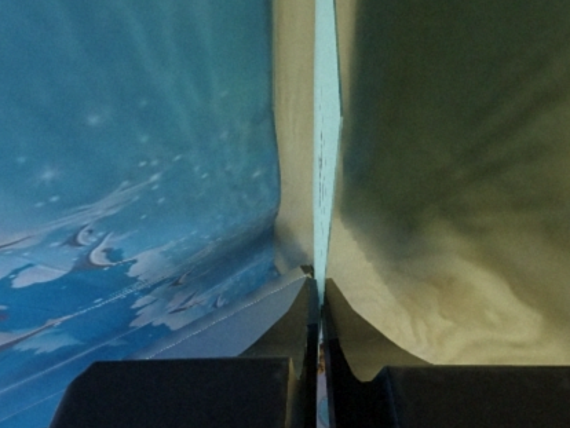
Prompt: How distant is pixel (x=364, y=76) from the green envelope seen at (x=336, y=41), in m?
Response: 0.12 m

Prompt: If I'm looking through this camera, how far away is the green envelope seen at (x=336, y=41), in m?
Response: 0.05 m

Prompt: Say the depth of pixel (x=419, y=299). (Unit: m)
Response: 0.21 m

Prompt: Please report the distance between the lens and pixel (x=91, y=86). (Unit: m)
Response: 0.19 m

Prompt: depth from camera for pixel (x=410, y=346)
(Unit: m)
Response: 0.26 m

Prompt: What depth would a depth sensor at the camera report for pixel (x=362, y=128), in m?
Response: 0.18 m

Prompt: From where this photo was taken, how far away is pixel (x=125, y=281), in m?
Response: 0.44 m

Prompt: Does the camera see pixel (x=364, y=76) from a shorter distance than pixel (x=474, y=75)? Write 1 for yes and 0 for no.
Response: 0

